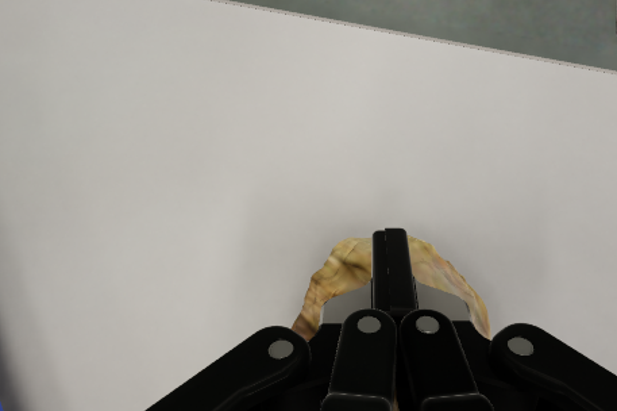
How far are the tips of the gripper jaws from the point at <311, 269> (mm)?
67 mm
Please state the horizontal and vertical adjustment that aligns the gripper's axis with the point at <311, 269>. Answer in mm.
30 mm left / 40 mm down
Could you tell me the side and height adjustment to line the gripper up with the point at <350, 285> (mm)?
12 mm left / 20 mm down
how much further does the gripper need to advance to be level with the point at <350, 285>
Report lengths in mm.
8 mm
